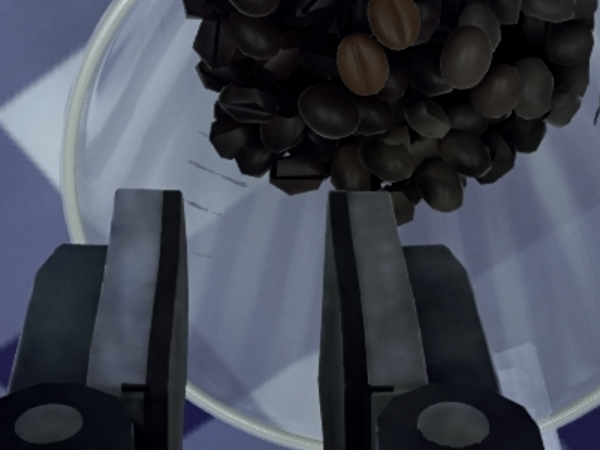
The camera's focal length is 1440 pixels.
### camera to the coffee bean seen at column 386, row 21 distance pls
The coffee bean seen at column 386, row 21 appears at a camera distance of 21.3 cm.

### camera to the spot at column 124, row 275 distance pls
The spot at column 124, row 275 appears at a camera distance of 12.8 cm.

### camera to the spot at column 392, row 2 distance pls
The spot at column 392, row 2 appears at a camera distance of 21.4 cm.

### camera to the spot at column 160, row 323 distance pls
The spot at column 160, row 323 appears at a camera distance of 12.2 cm.

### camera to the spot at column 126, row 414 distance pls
The spot at column 126, row 414 appears at a camera distance of 10.8 cm.

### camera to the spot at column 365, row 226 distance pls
The spot at column 365, row 226 appears at a camera distance of 13.7 cm.

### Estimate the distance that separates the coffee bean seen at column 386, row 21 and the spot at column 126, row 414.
The vector from the coffee bean seen at column 386, row 21 to the spot at column 126, row 414 has a length of 11.7 cm.

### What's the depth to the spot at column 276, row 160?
The spot at column 276, row 160 appears at a camera distance of 23.5 cm.

